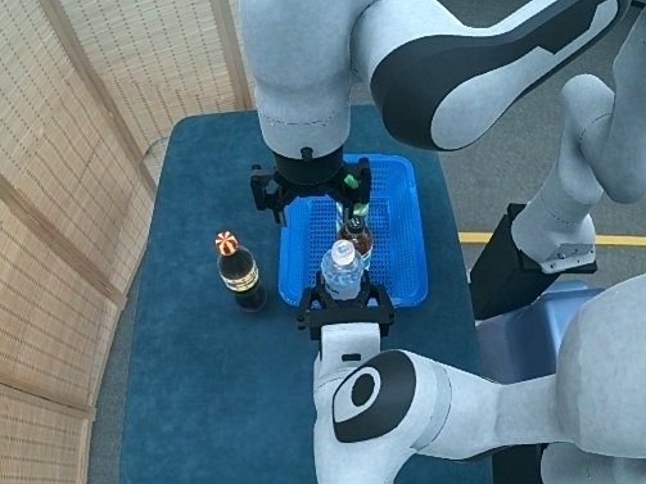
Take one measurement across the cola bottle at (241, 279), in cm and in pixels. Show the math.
Real size ≈ 5.7 cm
Endpoints: (228, 286), (258, 272)
Apparent size = √((258 − 228)² + (286 − 272)²) = 33 px
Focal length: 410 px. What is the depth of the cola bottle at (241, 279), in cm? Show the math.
Distance = focal length × real size ÷ apparent size = 410 × 5.7 ÷ 33 = 70.8 cm
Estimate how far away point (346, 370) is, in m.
0.449
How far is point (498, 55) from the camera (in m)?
0.222
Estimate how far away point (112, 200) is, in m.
1.537
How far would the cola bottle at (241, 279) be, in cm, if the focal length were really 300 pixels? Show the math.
Distance = focal length × real size ÷ apparent size = 300 × 5.7 ÷ 33 = 51.8 cm
